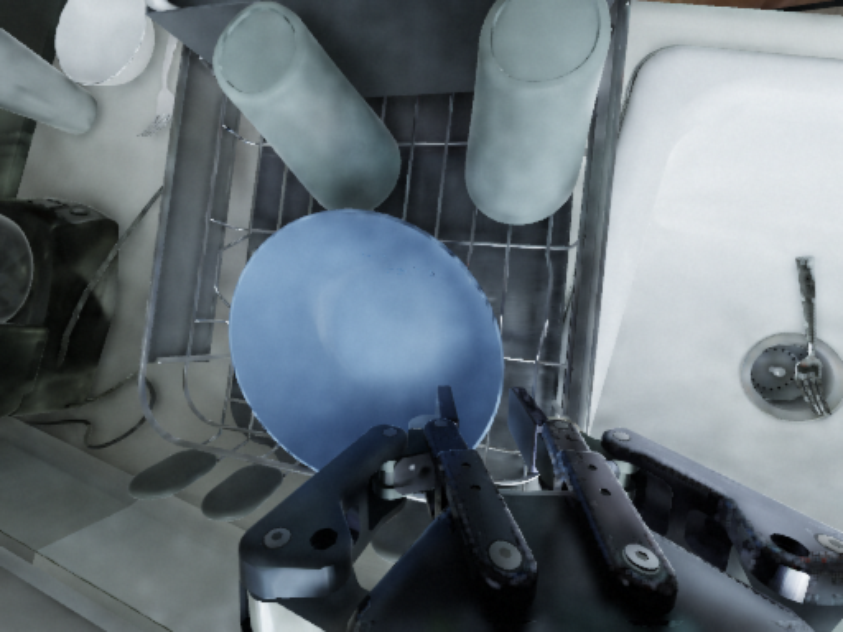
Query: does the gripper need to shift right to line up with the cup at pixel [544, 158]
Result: Yep
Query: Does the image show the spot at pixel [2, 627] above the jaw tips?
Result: Nope
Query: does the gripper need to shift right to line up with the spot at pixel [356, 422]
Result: Nope
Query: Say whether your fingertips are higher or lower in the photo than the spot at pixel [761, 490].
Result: Higher
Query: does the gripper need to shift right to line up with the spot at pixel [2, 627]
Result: Nope
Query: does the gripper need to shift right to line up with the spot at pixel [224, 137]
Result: Nope
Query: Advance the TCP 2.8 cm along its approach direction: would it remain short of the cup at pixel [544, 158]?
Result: Yep
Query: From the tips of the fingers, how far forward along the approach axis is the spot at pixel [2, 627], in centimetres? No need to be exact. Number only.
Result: 5
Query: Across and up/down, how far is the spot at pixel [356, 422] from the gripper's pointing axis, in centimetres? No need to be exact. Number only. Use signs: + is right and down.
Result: [-8, 5]
